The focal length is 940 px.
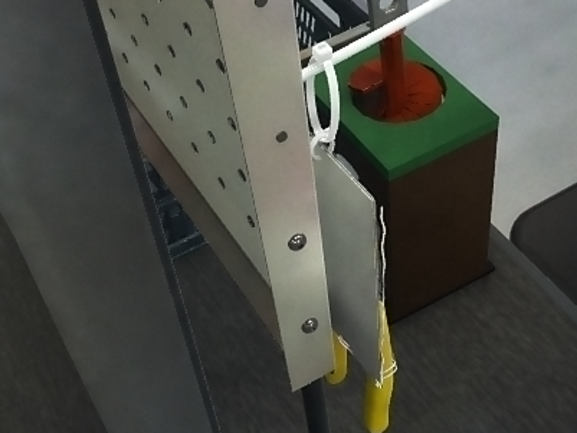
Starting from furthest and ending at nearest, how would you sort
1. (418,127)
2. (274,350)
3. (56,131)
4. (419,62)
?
(274,350)
(419,62)
(418,127)
(56,131)

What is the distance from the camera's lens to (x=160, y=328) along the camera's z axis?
0.169 meters

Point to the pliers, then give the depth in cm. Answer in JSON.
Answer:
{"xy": [346, 220], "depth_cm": 37.3}

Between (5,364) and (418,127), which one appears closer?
(418,127)

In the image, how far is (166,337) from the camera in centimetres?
16.7

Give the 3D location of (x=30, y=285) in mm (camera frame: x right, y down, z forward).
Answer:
(-224, 60, 810)

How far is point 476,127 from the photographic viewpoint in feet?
2.077

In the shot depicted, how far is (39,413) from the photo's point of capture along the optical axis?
72.0 cm

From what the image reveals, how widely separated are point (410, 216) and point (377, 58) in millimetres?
121

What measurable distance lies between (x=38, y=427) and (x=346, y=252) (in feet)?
1.356

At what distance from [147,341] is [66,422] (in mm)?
551

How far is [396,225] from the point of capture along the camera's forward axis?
0.657 m

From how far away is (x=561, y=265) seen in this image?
1401mm

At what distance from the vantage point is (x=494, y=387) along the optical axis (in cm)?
69.6

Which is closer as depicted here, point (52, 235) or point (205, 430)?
point (205, 430)

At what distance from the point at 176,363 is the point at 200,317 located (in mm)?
601

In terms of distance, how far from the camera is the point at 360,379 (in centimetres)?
71.2

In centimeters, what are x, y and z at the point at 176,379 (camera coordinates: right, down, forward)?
(-2.2, 3.2, 18.2)
